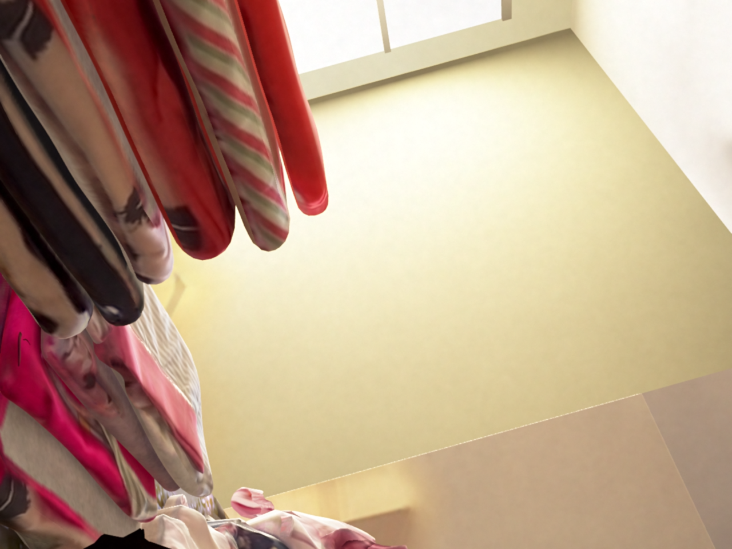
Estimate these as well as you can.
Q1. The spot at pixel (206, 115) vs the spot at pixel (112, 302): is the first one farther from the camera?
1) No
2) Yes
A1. 1

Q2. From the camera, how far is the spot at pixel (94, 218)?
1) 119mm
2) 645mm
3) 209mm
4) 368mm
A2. 4

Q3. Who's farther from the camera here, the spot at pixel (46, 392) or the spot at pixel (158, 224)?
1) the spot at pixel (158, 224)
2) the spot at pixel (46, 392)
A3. 2

